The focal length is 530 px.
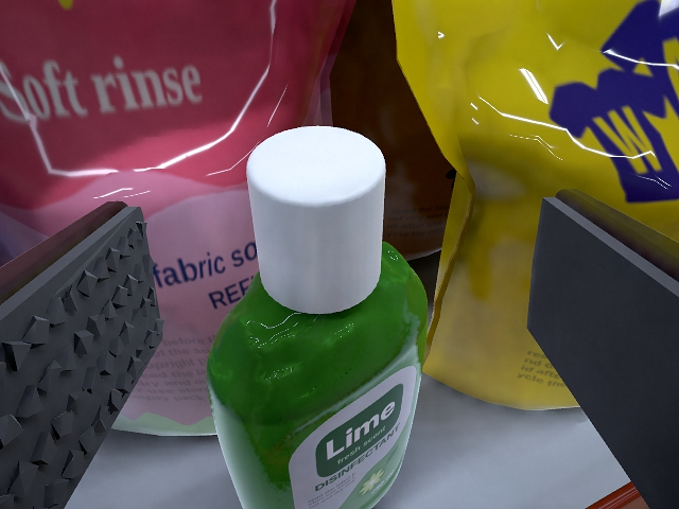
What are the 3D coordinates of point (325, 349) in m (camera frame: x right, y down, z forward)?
(-0.003, 0.023, 0.127)

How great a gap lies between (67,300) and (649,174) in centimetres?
16.2

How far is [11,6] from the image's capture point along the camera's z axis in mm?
143

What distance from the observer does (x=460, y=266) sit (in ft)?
0.694

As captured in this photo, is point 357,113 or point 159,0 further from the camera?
point 357,113

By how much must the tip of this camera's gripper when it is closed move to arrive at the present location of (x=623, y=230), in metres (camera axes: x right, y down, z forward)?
(0.035, -0.006, -0.023)

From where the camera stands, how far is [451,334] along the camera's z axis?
9.66 inches

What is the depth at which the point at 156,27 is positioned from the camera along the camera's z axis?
0.155m

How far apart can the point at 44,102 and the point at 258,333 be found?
0.090m

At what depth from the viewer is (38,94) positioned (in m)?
0.145

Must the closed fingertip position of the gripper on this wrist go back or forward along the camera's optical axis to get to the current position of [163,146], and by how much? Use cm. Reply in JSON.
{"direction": "forward", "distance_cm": 6.2}

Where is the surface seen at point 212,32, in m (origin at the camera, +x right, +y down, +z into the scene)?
(-0.038, -0.067, 0.158)

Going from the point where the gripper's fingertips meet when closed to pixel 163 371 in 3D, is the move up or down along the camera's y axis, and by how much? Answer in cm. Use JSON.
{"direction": "down", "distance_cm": 4.3}

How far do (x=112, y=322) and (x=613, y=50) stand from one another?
0.166 metres

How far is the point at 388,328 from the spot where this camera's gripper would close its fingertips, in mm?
53

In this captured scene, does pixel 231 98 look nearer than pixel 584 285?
No

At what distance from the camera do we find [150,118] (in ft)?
0.495

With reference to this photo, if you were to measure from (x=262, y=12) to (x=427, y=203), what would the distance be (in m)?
0.162

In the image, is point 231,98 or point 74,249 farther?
point 231,98

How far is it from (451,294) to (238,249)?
99mm

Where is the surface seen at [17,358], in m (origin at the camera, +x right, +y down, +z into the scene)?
(-0.031, 0.010, 0.050)

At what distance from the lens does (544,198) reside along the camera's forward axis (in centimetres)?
8.4

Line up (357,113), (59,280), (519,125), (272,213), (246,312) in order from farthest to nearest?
(357,113) → (519,125) → (246,312) → (272,213) → (59,280)

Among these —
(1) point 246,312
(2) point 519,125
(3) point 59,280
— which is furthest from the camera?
(2) point 519,125

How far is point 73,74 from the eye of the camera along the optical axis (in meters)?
0.148

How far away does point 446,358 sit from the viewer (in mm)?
262
